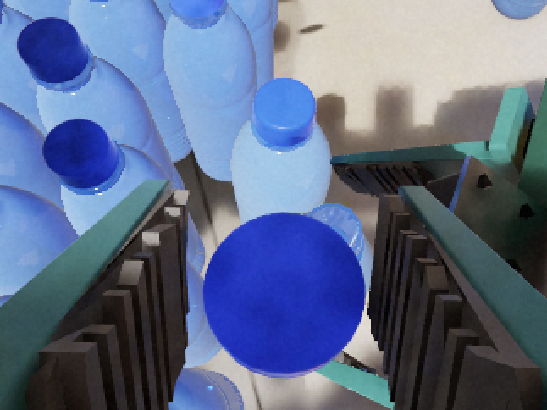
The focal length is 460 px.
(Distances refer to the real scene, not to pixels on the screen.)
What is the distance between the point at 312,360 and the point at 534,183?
102mm

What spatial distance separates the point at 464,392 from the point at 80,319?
0.033m

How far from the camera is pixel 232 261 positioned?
0.258ft

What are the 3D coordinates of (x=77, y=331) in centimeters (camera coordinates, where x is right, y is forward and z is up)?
(-1.6, 3.9, -1.1)

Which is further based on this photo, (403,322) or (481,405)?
(403,322)

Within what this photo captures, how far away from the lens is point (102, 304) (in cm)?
4.2

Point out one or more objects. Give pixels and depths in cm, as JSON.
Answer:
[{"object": "blue bottle cap", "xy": [297, 261], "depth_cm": 7.8}]

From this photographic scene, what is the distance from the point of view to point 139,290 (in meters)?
0.047

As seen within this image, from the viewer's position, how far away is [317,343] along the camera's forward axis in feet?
0.241

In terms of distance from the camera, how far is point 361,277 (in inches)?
3.08

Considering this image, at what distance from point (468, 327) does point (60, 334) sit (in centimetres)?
3.5

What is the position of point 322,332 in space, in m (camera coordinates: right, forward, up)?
(0.008, 0.074, -0.021)

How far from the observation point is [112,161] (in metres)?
0.206

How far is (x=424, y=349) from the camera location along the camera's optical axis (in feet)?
0.161

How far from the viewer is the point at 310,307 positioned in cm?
7.5

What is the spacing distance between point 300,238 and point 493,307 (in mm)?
42
